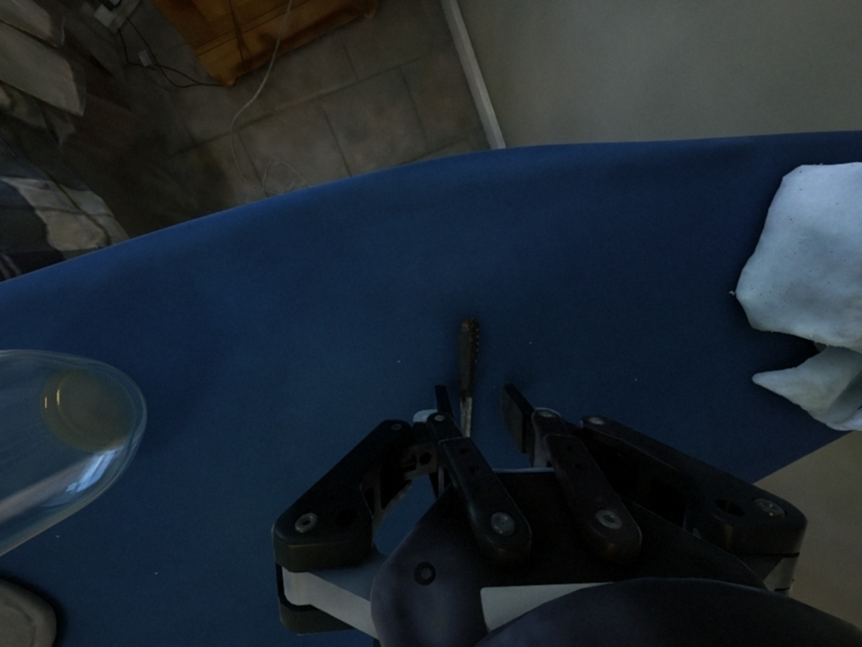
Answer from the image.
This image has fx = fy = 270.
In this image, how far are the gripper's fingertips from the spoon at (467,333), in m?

It measures 0.040 m.

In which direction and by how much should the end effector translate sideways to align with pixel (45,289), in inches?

9.7 in left, more or less.

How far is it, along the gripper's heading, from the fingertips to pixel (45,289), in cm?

Roughly 0.9 cm ahead of the tips.

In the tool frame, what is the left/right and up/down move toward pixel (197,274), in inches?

The gripper should go 6.3 in left and 2.9 in up.

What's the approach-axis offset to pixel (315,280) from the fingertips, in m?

Approx. 0.011 m.

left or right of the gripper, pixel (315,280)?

Left.

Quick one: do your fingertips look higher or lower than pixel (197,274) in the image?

In the image, the fingertips appear lower than pixel (197,274).

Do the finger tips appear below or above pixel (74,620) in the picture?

In the picture, the finger tips are above pixel (74,620).

